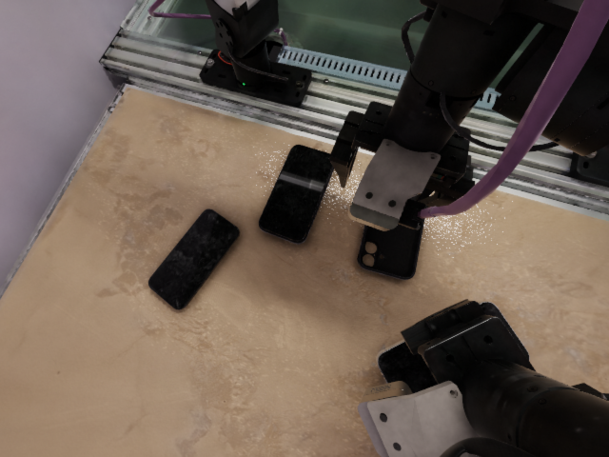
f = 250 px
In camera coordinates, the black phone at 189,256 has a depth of 36.1 cm.
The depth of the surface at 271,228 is 35.8 cm.
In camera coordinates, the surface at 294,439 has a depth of 31.0 cm.
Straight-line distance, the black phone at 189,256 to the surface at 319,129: 30.2 cm.
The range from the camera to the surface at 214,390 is 32.5 cm.
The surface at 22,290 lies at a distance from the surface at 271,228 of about 41.9 cm.
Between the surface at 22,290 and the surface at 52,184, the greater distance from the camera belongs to the surface at 52,184.
